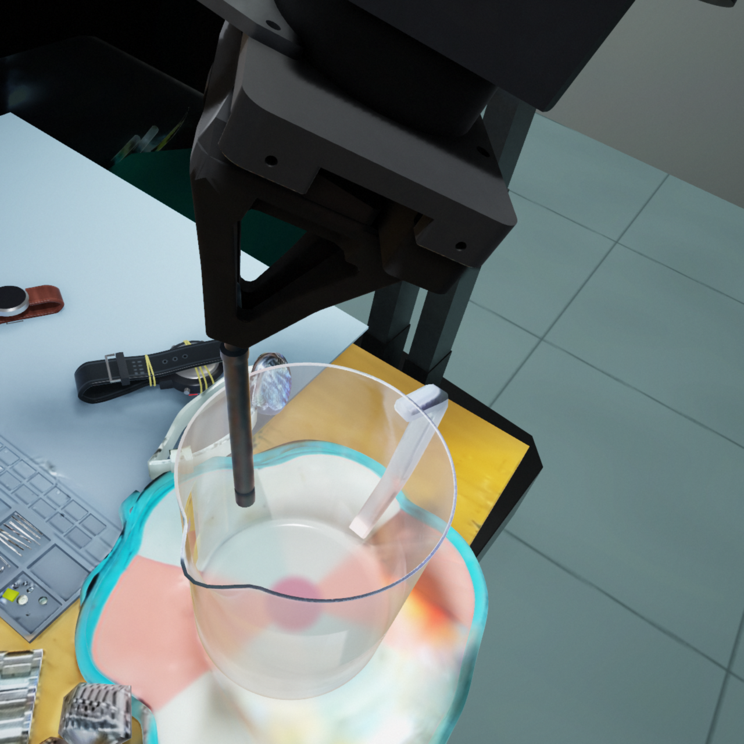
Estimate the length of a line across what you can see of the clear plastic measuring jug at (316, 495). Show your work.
Actual size ≈ 16.6 cm
Opposite edges: (306, 362), (331, 691)
Apparent size = √((331 − 306)² + (691 − 362)²) = 330 px
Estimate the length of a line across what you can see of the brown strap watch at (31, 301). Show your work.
Actual size ≈ 2.3 cm
Opposite edges: (31, 287), (32, 317)
Apparent size = √((32 − 31)² + (317 − 287)²) = 30 px
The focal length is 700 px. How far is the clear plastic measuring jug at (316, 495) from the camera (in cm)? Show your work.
Depth = focal length × actual size / apparent size = 700 × 16.6 / 330 = 35.2 cm
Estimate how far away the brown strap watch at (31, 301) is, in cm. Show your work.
Depth = focal length × actual size / apparent size = 700 × 2.3 / 30 = 53.7 cm
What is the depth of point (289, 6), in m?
0.15
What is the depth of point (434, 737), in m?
0.37
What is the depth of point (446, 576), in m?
0.43
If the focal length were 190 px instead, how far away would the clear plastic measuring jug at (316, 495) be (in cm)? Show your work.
Depth = focal length × actual size / apparent size = 190 × 16.6 / 330 = 9.6 cm
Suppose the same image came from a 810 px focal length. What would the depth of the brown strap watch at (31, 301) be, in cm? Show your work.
Depth = focal length × actual size / apparent size = 810 × 2.3 / 30 = 62.1 cm
